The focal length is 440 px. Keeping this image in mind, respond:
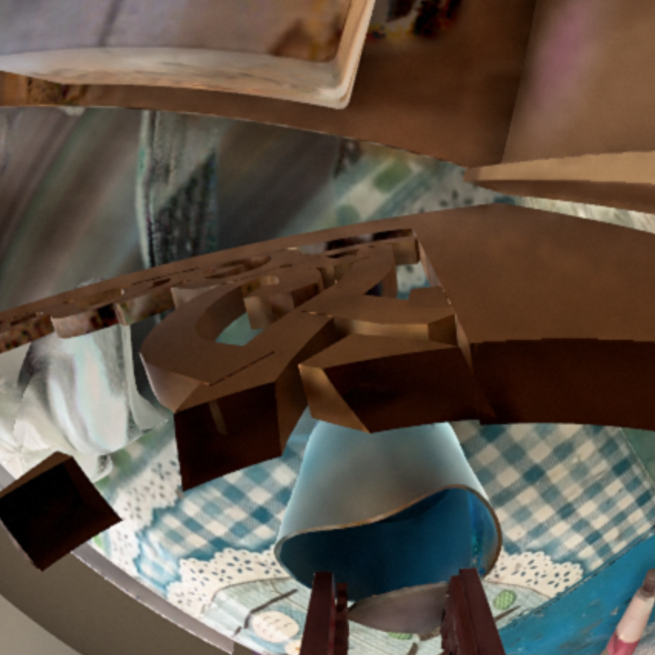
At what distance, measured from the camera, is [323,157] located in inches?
4.88

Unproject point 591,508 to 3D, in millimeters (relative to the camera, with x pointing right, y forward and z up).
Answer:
(117, 158, -82)

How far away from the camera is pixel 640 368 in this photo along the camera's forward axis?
1.7 centimetres

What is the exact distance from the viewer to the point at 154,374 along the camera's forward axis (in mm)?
23

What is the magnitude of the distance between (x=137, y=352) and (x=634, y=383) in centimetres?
15.8

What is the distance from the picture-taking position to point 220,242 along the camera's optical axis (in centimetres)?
13.5

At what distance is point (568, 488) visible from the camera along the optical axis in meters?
0.155

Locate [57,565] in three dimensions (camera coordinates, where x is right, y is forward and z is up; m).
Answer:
(-1.072, 1.305, -0.908)

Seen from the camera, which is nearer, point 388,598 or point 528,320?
point 528,320

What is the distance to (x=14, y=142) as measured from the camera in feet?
0.421

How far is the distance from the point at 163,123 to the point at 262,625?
0.790ft

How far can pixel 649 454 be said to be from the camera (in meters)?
0.143

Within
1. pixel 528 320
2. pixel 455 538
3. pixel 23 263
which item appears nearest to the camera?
pixel 528 320

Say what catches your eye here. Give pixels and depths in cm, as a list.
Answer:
- pink rotary drill handpiece [641,609]: 16.2 cm
- small greyish-pink shard [411,601]: 8.1 cm

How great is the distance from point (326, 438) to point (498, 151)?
0.086m

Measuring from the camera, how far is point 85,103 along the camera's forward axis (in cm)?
7.9

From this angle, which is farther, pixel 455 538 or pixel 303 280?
pixel 455 538

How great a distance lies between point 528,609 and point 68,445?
230mm
